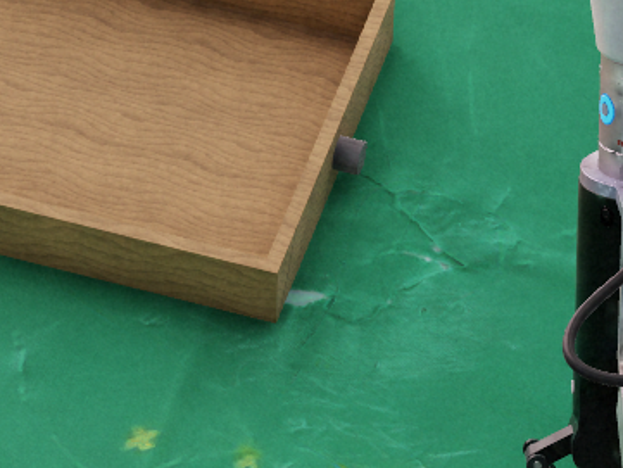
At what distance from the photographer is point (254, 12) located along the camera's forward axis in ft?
7.992

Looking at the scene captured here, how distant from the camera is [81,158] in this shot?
7.760 ft

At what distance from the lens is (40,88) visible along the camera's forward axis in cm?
239.7

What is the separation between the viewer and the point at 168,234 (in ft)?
7.499

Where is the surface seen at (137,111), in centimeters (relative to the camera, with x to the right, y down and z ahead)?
(-9.1, -6.4, 238.8)

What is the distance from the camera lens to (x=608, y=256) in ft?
6.717

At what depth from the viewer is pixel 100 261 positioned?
230.5 centimetres

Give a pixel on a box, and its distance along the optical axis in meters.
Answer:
(95, 80), 2.402 meters

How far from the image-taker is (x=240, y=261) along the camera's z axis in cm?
227.5

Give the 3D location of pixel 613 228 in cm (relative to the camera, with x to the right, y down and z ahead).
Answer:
(13.6, -0.2, 204.2)

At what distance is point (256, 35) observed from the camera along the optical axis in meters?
2.426
